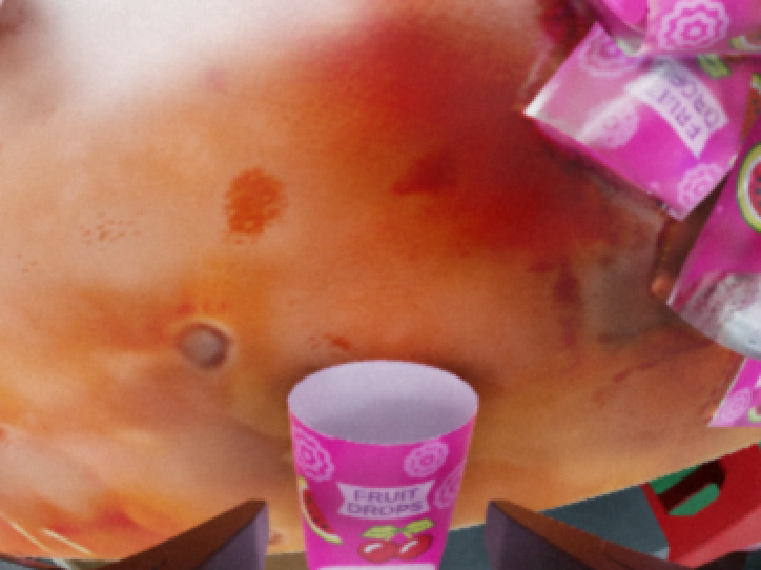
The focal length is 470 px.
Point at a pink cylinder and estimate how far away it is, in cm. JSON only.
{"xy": [350, 465], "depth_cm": 9.4}
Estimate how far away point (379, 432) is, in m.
0.12
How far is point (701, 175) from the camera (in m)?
0.07
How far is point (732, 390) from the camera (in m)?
0.12
